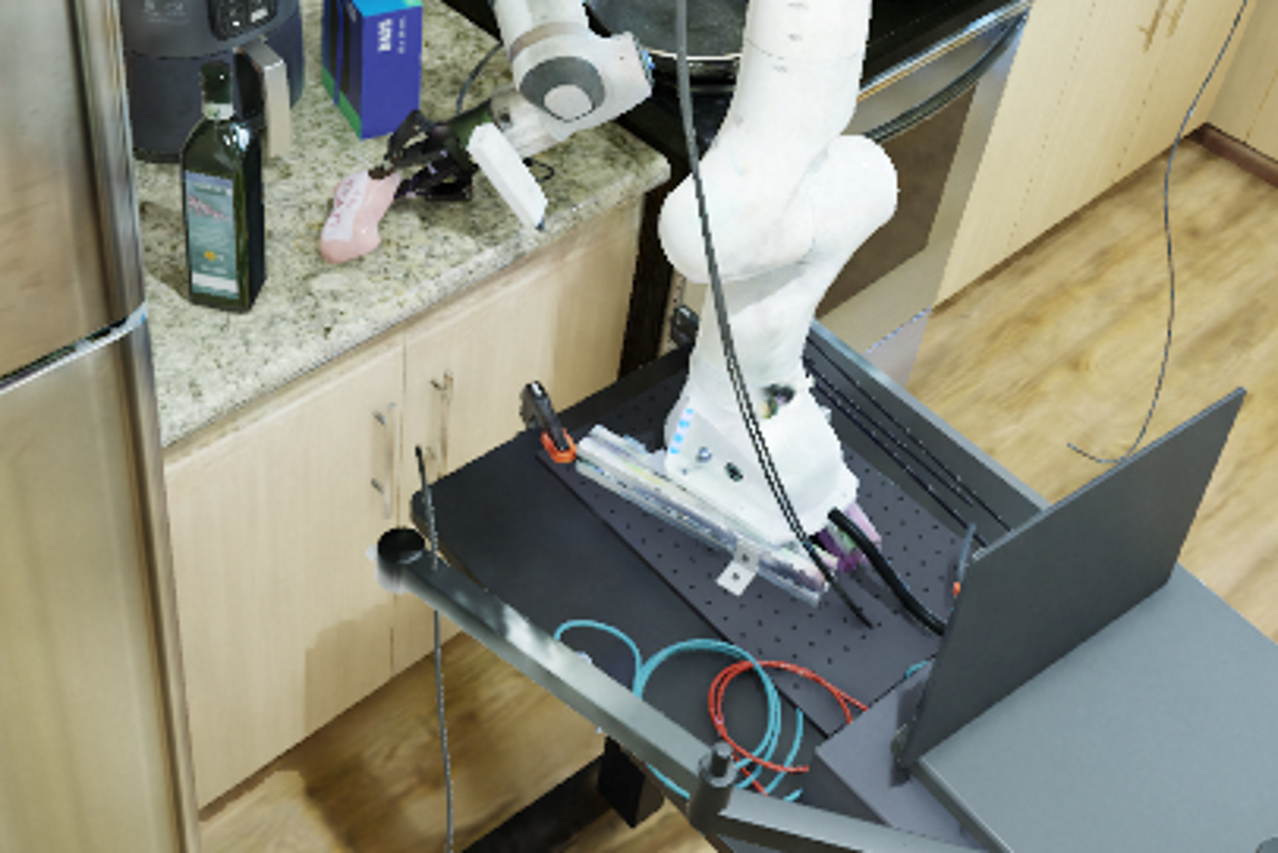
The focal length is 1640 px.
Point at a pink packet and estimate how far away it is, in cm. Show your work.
Position in the image: (354, 203)
Edges: (339, 264), (369, 179)
Size in the image = √((369 - 339)² + (264 - 179)²) = 90 px
Actual size ≈ 10.7 cm
Distance = focal length × actual size / size in the image = 1640 × 10.7 / 90 = 195.0 cm
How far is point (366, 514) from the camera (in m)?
2.15
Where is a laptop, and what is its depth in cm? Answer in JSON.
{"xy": [1074, 700], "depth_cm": 154.8}
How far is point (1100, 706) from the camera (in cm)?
154.5
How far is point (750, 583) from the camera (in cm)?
175.0
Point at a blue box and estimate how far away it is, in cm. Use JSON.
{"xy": [376, 61], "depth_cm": 204.1}
